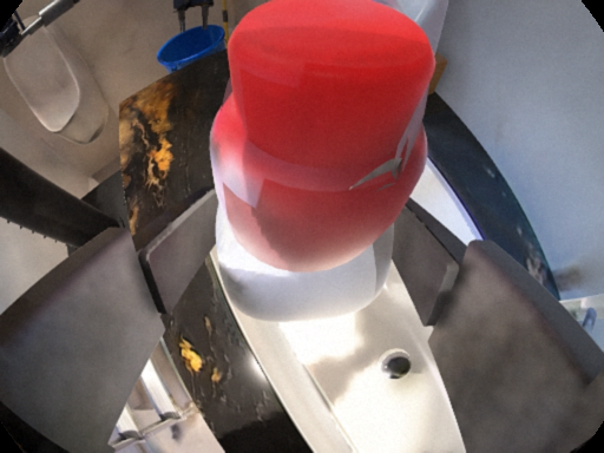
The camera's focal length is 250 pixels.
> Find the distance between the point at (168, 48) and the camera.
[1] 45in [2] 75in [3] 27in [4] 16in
3
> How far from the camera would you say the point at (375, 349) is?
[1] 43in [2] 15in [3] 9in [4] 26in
2
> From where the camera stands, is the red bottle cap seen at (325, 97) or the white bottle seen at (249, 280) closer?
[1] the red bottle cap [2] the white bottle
1
